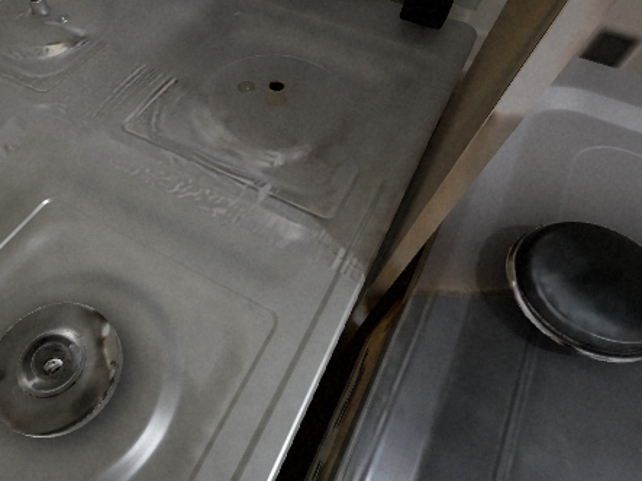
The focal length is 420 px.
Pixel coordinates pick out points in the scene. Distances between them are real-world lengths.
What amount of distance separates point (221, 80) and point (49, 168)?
0.516 ft

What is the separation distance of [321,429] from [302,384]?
0.167m

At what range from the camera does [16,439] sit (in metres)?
0.185

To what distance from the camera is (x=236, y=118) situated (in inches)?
12.86

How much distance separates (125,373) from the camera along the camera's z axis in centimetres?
21.2

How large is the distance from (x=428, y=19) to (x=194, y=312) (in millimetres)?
339

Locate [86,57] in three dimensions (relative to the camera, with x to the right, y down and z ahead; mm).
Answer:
(-210, -164, 340)

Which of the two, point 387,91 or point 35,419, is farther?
point 387,91

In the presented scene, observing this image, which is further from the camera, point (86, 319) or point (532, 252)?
point (532, 252)

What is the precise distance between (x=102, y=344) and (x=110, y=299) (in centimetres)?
3.7

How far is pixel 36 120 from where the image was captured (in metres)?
0.295

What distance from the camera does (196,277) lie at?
0.818 feet

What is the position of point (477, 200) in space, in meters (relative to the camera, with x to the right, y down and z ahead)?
(0.103, -0.028, 0.319)

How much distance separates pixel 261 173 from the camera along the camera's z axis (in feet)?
1.009

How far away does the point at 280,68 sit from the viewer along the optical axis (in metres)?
0.365

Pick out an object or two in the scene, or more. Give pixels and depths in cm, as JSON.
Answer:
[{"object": "large black burner cap", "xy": [586, 260], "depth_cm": 27.7}, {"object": "gas stove", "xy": [100, 22], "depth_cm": 37.3}]

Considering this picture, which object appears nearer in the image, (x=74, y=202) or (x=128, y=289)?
(x=128, y=289)

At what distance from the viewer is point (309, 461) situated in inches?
13.82
